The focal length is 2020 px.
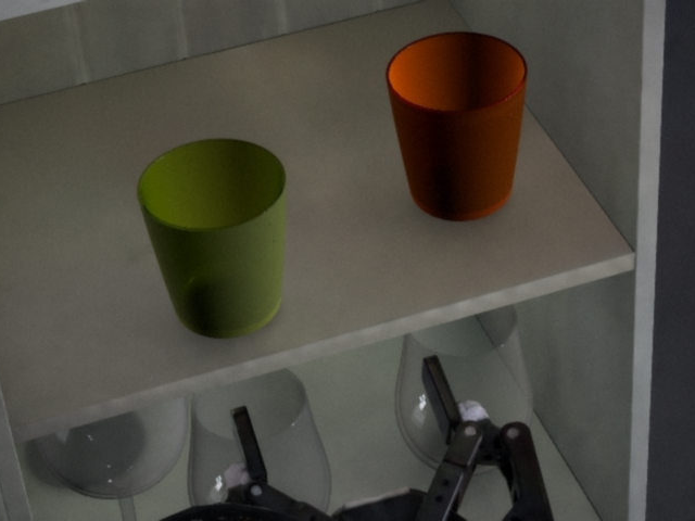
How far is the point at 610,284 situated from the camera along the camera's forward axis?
1.15m

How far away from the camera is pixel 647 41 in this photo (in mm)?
1011

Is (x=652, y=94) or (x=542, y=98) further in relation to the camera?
(x=542, y=98)

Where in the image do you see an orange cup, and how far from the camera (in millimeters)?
(468, 81), 1137 millimeters

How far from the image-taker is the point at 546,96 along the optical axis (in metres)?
1.17

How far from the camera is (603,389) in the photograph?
3.980 feet

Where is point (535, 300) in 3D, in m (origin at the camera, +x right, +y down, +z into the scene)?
(0.120, 0.025, 1.295)

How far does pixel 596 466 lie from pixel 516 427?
372 mm

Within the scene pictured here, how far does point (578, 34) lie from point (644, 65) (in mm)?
82

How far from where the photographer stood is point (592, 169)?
3.706 ft

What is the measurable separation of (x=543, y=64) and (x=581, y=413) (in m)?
0.23

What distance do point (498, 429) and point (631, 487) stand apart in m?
0.33

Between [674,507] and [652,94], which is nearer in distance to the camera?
[652,94]

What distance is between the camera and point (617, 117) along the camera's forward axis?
1071 mm

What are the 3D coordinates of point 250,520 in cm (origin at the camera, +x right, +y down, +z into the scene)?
(-4.3, 11.5, 89.6)

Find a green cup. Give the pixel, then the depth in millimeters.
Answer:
[237,205], 1080 millimeters

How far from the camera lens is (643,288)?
1.12 meters

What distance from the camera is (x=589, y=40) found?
1081 mm

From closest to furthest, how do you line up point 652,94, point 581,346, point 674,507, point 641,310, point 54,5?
point 54,5, point 652,94, point 641,310, point 581,346, point 674,507
